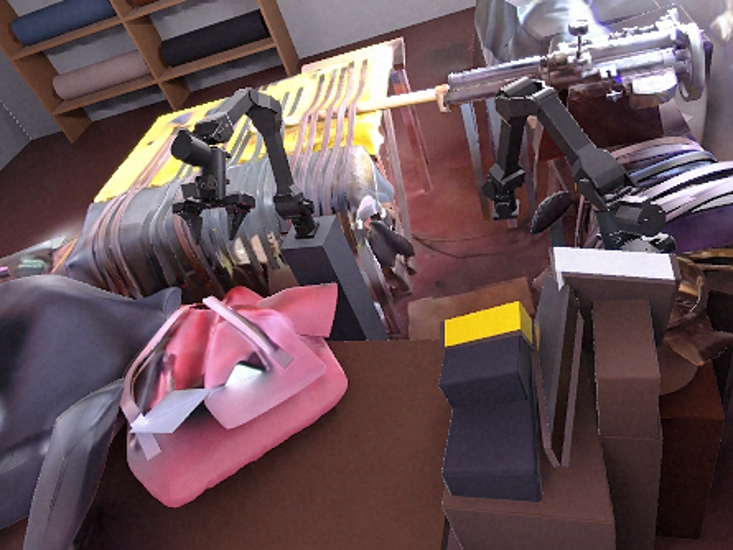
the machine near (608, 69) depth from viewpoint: 57.3 inches
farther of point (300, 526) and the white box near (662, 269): point (300, 526)
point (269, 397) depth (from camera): 44.9 inches
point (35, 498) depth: 46.5 inches
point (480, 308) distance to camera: 90.0 inches
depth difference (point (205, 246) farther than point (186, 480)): 33.5 inches
